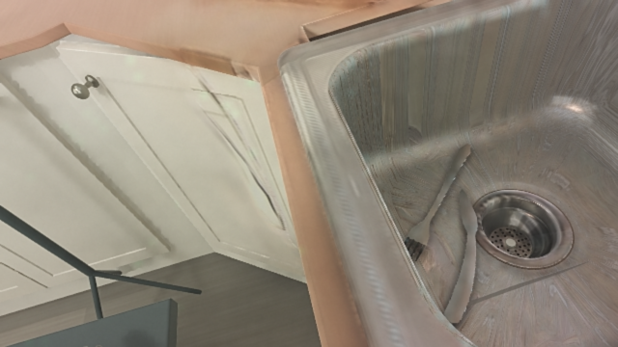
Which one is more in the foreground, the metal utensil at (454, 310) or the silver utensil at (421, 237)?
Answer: the metal utensil
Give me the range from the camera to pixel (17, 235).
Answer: 1.025 m
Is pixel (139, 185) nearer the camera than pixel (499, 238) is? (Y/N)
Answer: N
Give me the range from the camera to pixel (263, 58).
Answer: 0.452 m
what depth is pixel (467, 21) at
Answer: 0.426 m
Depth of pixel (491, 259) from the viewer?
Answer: 0.428 m
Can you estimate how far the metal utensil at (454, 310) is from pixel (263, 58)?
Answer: 0.373 m
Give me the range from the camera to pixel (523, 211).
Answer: 0.484 m
